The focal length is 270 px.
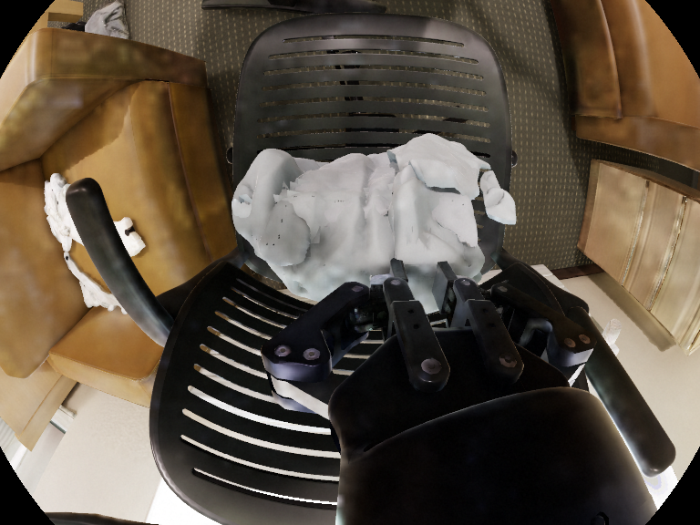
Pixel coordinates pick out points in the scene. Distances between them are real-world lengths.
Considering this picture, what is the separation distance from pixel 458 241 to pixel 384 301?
8.0cm

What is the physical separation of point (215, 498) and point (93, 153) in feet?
2.34

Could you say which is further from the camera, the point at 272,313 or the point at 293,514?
the point at 272,313

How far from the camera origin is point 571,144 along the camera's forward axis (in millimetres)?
731

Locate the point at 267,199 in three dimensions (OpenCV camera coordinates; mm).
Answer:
(-56, -43, 176)

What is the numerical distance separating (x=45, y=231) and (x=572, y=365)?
1.09 metres

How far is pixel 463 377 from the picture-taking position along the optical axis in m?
0.07

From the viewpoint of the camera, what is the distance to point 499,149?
362 millimetres

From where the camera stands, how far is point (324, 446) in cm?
24.0

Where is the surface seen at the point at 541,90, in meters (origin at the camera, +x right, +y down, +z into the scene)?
(0.678, -0.607, 0.658)

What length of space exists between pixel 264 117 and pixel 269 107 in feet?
0.06

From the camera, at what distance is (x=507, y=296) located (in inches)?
4.39

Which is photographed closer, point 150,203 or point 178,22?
point 150,203

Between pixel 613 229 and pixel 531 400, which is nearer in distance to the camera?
pixel 531 400

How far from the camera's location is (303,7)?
53.1 cm

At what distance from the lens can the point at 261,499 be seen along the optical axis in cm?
18.4

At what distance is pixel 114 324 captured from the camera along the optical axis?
1.744ft
